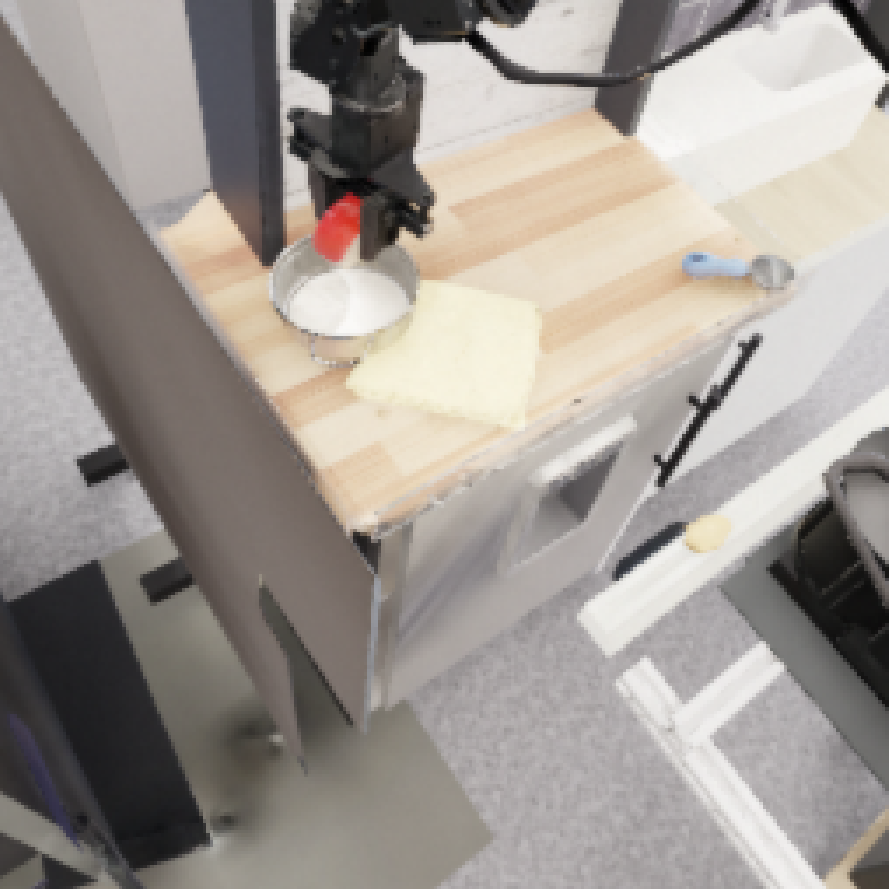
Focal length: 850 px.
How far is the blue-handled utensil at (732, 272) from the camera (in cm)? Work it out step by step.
True size ≈ 9.4 cm
Opposite edges: (682, 270), (797, 275)
Size in the image = √((797 - 682)² + (275 - 270)²) = 115 px
Distance = focal length · true size / size in the image = 850 · 9.4 / 115 = 69.5 cm
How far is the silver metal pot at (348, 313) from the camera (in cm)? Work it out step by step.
True size ≈ 9.5 cm
Opposite edges: (270, 296), (415, 308)
Size in the image = √((415 - 270)² + (308 - 296)²) = 145 px
Distance = focal length · true size / size in the image = 850 · 9.5 / 145 = 55.7 cm
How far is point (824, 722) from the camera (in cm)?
110.0
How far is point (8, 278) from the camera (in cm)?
124.8
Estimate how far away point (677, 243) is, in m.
0.679
